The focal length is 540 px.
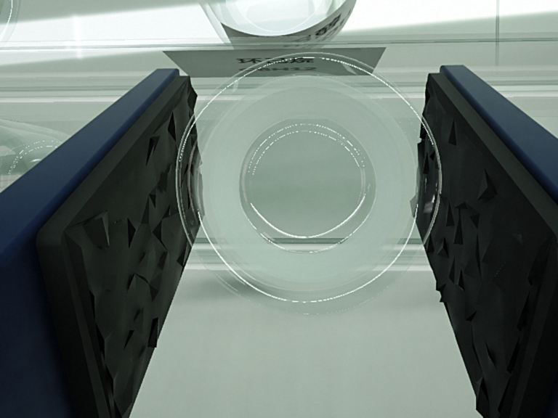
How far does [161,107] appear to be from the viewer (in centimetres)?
7.0

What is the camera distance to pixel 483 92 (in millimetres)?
70

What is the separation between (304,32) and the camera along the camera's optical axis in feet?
0.407

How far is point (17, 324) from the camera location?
0.128ft

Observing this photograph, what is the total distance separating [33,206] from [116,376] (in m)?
0.019

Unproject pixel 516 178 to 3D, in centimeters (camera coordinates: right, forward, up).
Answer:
(2.1, 4.8, 0.3)

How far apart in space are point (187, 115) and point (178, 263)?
0.022 m

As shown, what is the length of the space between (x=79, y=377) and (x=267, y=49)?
3.28 inches

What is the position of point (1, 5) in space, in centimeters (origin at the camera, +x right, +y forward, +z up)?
(-7.7, 14.9, 5.6)

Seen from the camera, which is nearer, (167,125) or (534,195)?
(534,195)

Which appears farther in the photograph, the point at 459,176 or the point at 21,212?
the point at 459,176

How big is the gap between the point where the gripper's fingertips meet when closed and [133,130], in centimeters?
3.5

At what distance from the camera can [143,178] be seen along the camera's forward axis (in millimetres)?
61

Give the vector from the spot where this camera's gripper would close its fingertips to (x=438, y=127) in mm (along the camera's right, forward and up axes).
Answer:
(17, -16, 1)

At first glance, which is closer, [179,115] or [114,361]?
[114,361]

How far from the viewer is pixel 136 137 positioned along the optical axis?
0.060 meters

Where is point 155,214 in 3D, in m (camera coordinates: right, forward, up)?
(-0.015, 0.066, -0.001)

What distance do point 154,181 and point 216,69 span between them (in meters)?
0.073

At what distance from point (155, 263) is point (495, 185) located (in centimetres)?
4.0

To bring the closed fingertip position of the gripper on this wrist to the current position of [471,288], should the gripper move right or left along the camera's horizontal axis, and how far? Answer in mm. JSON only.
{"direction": "right", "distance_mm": 17}

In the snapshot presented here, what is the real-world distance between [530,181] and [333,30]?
100 mm

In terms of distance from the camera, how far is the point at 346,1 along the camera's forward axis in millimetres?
123

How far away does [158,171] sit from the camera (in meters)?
0.067

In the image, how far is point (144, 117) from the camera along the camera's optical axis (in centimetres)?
6.7
